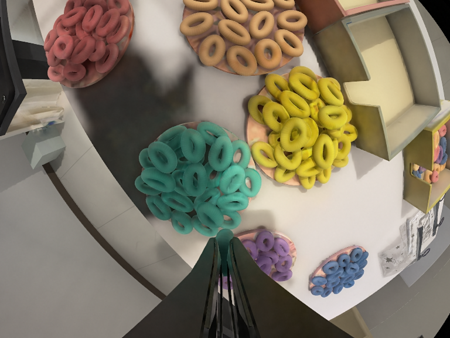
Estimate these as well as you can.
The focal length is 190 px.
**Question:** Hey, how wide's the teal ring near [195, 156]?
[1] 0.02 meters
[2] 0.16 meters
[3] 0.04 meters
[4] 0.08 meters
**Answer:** [1]

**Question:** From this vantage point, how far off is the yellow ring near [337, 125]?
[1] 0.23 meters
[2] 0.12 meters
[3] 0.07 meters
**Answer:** [2]

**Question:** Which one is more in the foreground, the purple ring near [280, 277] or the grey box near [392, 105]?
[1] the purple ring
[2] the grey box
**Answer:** [2]

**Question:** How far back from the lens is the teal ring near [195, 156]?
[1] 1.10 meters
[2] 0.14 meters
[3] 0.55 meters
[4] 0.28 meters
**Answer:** [2]

